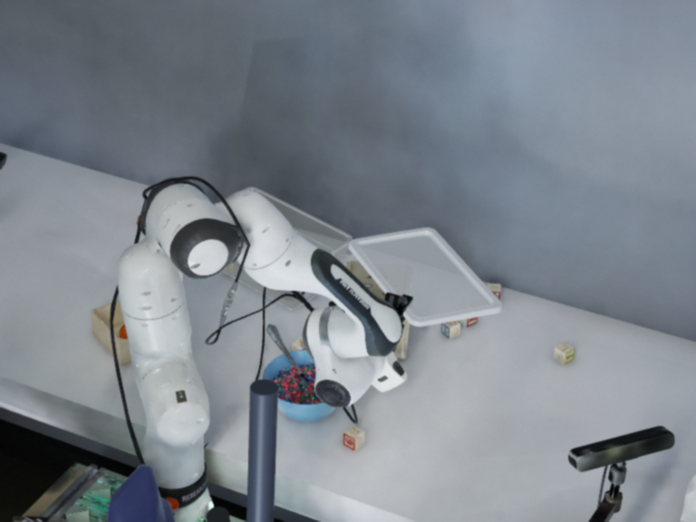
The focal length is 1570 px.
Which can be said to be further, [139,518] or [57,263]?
[57,263]

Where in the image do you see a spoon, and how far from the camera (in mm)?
[269,328], 3205 mm

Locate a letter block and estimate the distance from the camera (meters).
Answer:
(358, 436), 3.038 meters

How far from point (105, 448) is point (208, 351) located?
1.242m

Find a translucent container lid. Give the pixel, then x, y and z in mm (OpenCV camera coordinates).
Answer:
(436, 285), at (179, 49, 3194)

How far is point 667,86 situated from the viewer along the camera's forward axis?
3.076 metres

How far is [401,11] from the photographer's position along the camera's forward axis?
325.8cm

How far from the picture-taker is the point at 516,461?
3031mm

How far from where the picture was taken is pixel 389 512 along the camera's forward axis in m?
2.911

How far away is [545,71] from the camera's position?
10.433 feet

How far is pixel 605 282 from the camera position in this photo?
3379 millimetres

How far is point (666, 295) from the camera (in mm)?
3327

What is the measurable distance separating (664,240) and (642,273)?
100mm

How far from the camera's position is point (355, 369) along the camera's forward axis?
285.7 centimetres

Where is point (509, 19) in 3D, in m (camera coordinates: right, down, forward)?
(0.324, -0.484, 3.156)

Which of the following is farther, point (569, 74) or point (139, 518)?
point (569, 74)

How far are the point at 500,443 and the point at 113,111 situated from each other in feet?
4.298

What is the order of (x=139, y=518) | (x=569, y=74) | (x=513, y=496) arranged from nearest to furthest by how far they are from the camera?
1. (x=139, y=518)
2. (x=513, y=496)
3. (x=569, y=74)

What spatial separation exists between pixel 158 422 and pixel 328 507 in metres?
0.450

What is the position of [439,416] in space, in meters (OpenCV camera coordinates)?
(0.183, 0.310, 3.138)
